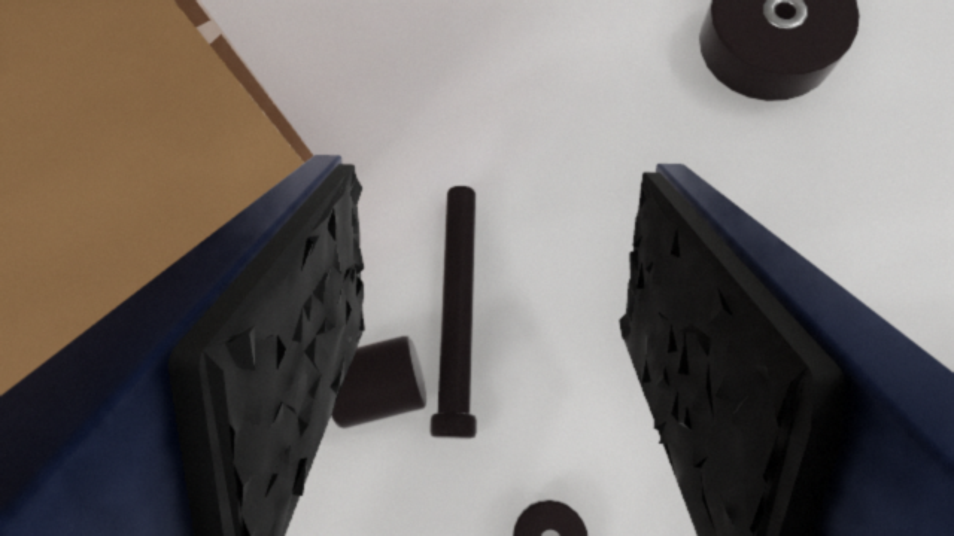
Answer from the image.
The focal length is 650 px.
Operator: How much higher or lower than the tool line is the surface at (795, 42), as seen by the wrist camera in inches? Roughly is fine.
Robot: Up 1 in
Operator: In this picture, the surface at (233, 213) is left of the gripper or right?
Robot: Left
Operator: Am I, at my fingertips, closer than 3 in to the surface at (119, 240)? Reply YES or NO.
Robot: YES
